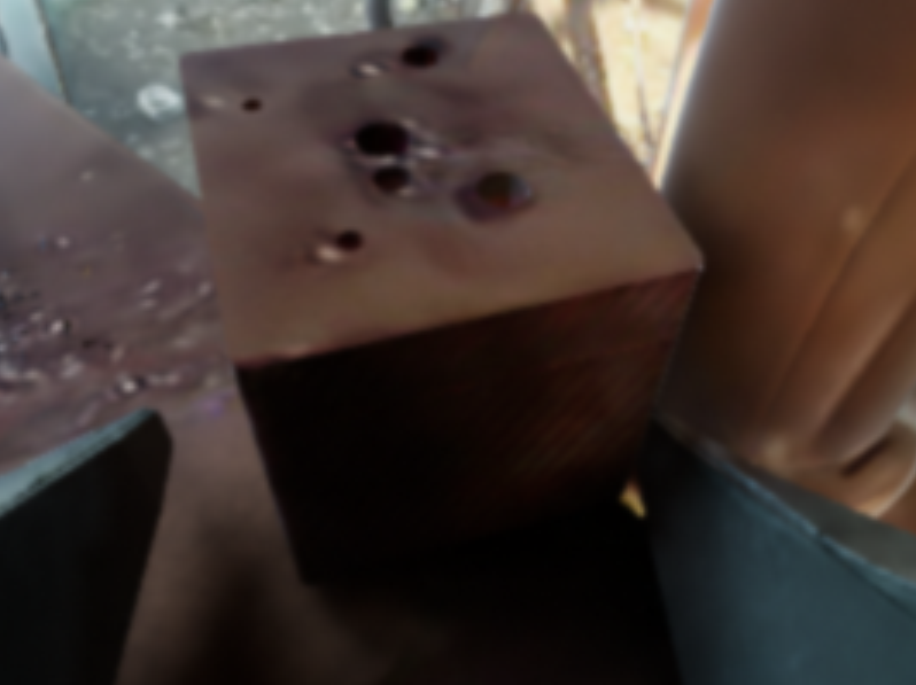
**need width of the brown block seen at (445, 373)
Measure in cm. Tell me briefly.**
Best guess: 6.5 centimeters.

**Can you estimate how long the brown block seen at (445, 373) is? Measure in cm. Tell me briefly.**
About 9.2 centimeters, I think.

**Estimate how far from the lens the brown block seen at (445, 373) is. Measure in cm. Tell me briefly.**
Looks like 11.0 centimeters.

